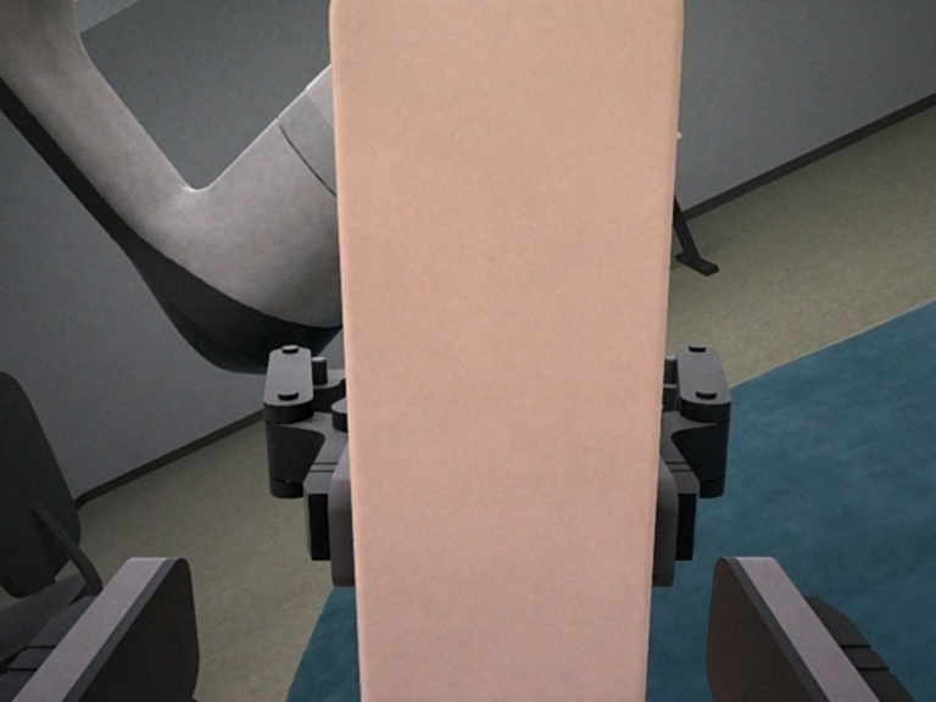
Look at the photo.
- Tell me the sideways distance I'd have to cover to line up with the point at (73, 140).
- Left by 7 inches.
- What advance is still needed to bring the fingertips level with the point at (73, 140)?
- 10 inches.
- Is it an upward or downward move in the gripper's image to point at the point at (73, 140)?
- Up.
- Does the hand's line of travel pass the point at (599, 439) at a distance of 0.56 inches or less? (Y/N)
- N.
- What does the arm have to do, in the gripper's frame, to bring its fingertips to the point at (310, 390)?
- Left by 1 inch, up by 0 inches and forward by 3 inches.
